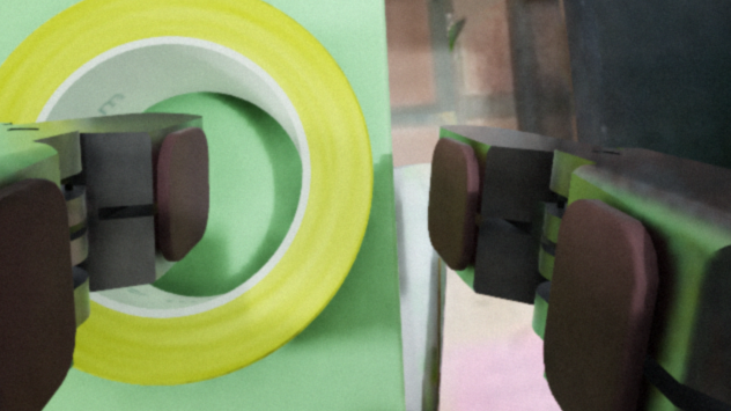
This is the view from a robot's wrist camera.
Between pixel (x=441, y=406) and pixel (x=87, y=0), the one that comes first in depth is pixel (x=87, y=0).
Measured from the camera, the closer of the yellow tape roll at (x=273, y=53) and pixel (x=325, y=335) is the yellow tape roll at (x=273, y=53).
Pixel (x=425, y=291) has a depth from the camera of 0.231 m.
